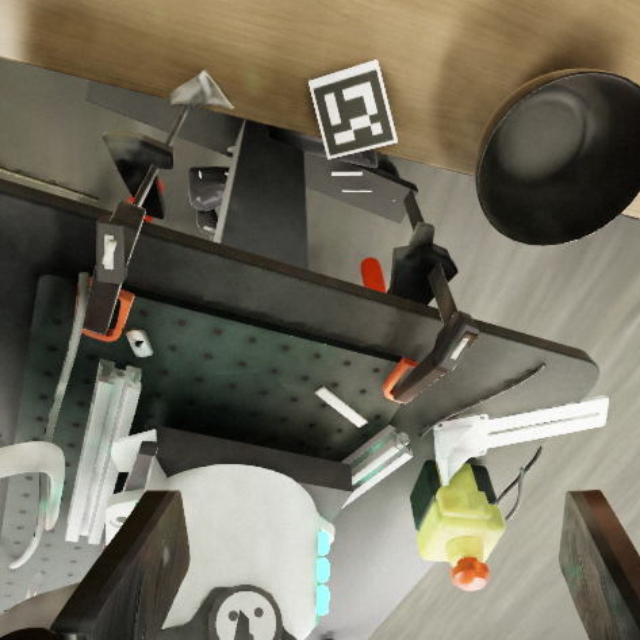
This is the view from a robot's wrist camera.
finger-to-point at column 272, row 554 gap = 29.1 centimeters.
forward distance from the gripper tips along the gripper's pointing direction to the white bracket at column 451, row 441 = 32.0 centimeters.
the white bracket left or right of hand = Right.
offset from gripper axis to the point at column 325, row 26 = 5.1 centimeters left / 17.4 centimeters up.
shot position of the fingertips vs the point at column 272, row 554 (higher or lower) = Higher.
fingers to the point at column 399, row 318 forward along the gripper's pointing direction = 28.7 centimeters.
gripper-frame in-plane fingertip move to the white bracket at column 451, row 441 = 6.0 centimeters right / 18.0 centimeters down.
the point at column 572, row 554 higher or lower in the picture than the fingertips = Lower.
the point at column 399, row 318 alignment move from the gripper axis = 1.1 centimeters right / 5.0 centimeters down.
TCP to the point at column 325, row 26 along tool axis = 40.1 centimeters.
